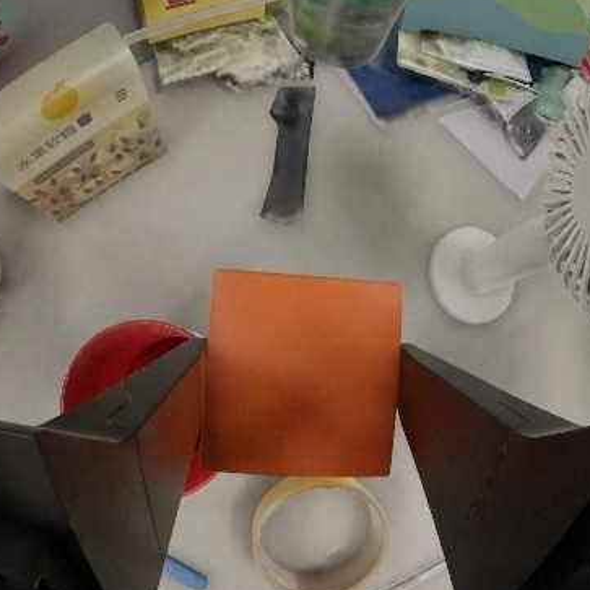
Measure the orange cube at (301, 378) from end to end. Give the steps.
True span ≈ 5.2 cm
Edges: (295, 475), (309, 274)
Apparent span = √((309 - 295)² + (475 - 274)²) = 201 px
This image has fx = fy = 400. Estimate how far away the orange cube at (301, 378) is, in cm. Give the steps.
Distance = focal length × true span / apparent span = 400 × 5.2 / 201 = 10.3 cm
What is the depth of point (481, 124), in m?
0.289
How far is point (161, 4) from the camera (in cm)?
22.3
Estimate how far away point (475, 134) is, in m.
0.287
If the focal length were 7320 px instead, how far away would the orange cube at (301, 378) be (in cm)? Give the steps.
Distance = focal length × true span / apparent span = 7320 × 5.2 / 201 = 189.4 cm
